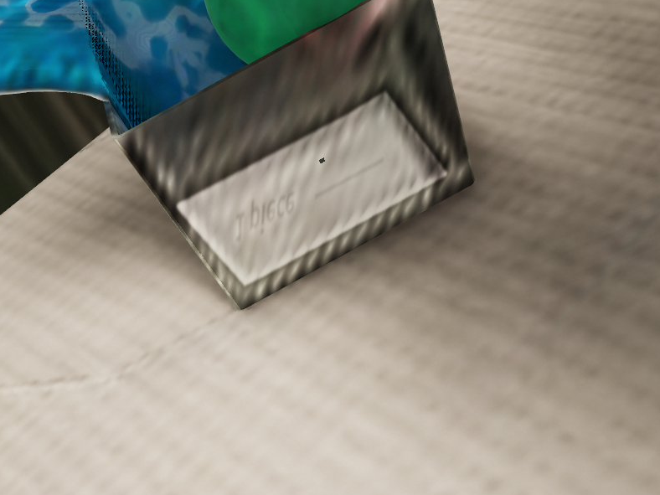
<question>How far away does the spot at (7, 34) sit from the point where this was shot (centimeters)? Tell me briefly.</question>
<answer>Roughly 29.9 centimeters from the viewpoint.</answer>
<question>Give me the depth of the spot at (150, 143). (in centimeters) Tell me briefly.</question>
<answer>Somewhere near 28.0 centimeters.</answer>
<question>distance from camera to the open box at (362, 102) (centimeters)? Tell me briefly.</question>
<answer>Depth: 30.2 centimeters.</answer>
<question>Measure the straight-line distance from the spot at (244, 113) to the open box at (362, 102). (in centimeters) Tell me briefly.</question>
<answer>About 4.0 centimeters, straight-line.</answer>
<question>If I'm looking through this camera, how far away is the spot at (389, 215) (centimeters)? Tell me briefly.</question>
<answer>Somewhere near 33.1 centimeters.</answer>
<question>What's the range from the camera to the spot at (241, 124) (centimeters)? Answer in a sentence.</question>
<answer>Its depth is about 28.9 centimeters.</answer>
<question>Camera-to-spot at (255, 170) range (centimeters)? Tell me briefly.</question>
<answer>Depth: 30.0 centimeters.</answer>
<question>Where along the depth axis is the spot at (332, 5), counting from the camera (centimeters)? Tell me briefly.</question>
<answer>Roughly 28.1 centimeters from the viewpoint.</answer>
